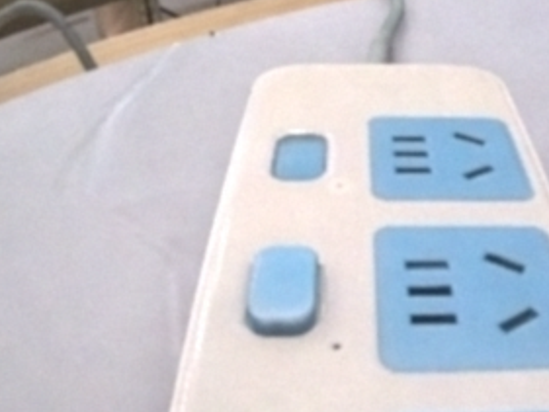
Which one is closer up, point [534, 192] or the white power strip at [448, 370]? Reply in plain English.
Of point [534, 192] and the white power strip at [448, 370], the lower depth value goes to the white power strip at [448, 370].

Camera-to-point [309, 14] range? In centimeters, please. Reply in plain English.
The scene depth at point [309, 14] is 29.3 centimeters.

Find the depth of point [61, 77]. In centimeters, please. Reply in plain English.
The camera sees point [61, 77] at a depth of 33.1 centimeters.

How far is point [409, 360] from where the picture was taken? In centimeters, please. Reply in plain English.
The distance between the lens and point [409, 360] is 8.7 centimeters.

How far is point [333, 151] from me, looking through this camera? In centimeters, please. Reply in plain English.
In this image, the depth of point [333, 151] is roughly 13.4 centimeters.

Determine whether point [14, 389] is positioned farther from the camera than point [381, 293]. Reply YES or NO.
YES

How far does point [333, 151] sit from point [381, 293]? In centimeters, please. Reply in plain English.
The estimated distance from point [333, 151] to point [381, 293] is 4.5 centimeters.

